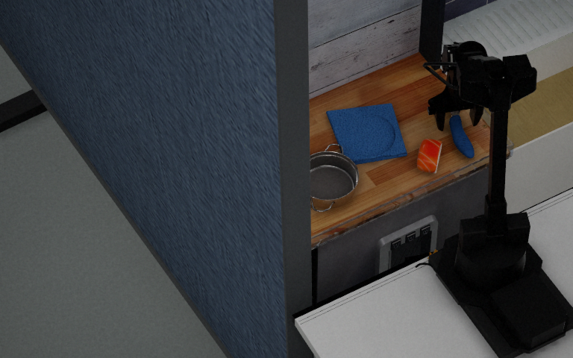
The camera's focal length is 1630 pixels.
Depth estimate for the blue cloth located at [370, 134], please. I need it in m. Answer in a sentence.
Answer: It's 2.68 metres away.
How far does the spot at pixel [357, 48] lie from the point of view of this shot in m? Tell me briefly.
Answer: Depth: 2.70 metres.
Give the range difference of the silver metal pot located at [341, 187] relative to the spot at pixel [500, 96]. I need it in m. Tell me briefly.
Answer: Close to 0.36 metres.
Between the silver metal pot located at [341, 187] and the fork located at [456, 130], what's the distance in m? Tell me briefly.
Answer: Around 0.22 metres, point to point.
